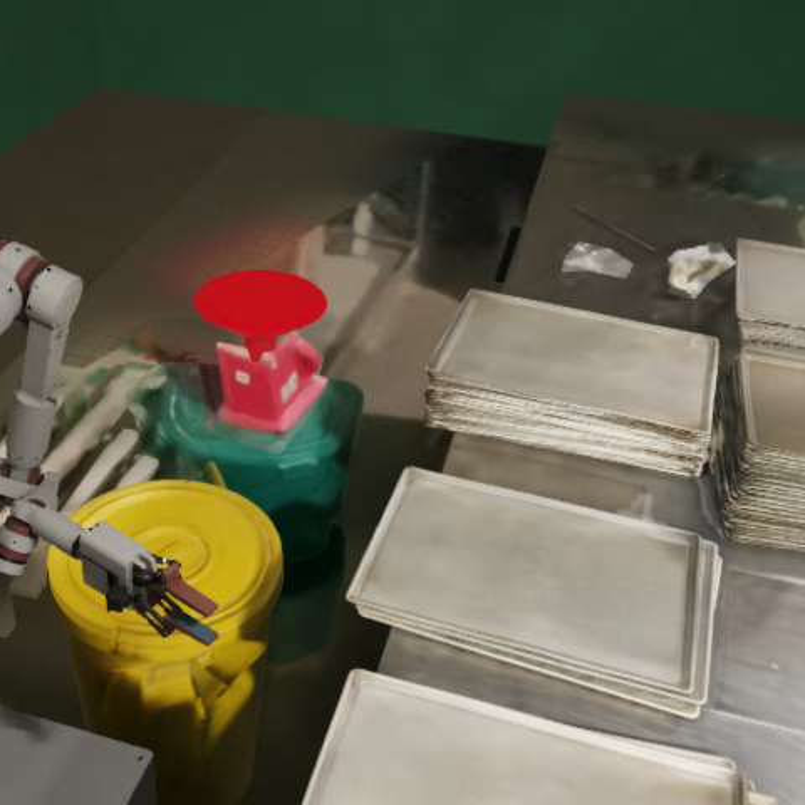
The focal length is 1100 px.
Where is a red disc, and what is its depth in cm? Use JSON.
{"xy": [254, 314], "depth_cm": 250.8}
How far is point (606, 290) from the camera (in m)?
2.35
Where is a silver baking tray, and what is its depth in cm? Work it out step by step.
Location: (505, 545)
Endpoints: (375, 528), (697, 615)
Size in the image = sqrt((697 - 375)**2 + (615 - 528)**2) = 334 px
Physical size ~ 46.4 cm
Distance from the camera = focal length * physical size / size in the image = 1100 * 46.4 / 334 = 152.8 cm
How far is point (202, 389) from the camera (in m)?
2.72
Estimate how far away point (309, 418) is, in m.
2.63
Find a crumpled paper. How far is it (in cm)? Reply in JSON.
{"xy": [691, 279], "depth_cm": 235.5}
